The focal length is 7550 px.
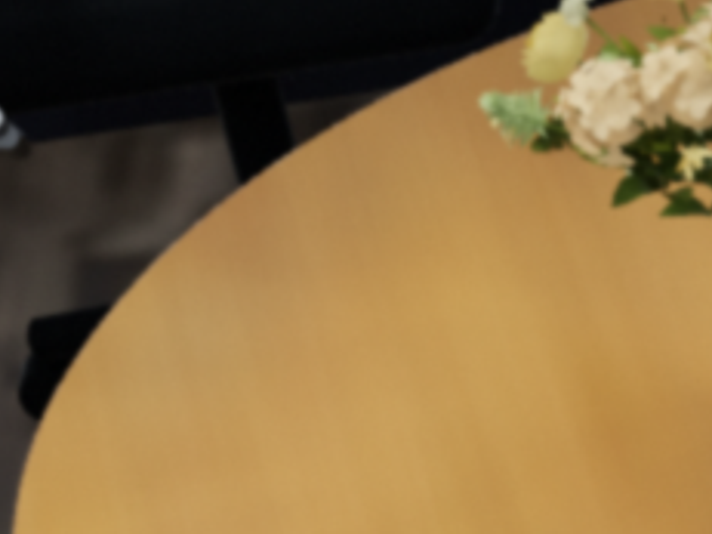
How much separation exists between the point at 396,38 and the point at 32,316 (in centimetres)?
72.9

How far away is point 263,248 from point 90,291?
144.3 cm

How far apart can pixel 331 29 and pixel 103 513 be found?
1.065 metres

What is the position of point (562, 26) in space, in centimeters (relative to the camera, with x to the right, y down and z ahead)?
(11.9, -13.8, 433.7)

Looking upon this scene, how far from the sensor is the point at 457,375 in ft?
15.146

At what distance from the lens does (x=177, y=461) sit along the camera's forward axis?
4.604 meters

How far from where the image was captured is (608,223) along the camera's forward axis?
472.4 centimetres

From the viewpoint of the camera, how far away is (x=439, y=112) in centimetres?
488.2

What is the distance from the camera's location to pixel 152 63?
18.385ft

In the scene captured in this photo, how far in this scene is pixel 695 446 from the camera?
449.5cm

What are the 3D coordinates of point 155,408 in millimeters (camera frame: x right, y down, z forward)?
(-124, 88, 4659)

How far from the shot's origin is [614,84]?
4.279 m

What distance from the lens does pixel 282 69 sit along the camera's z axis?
220.69 inches
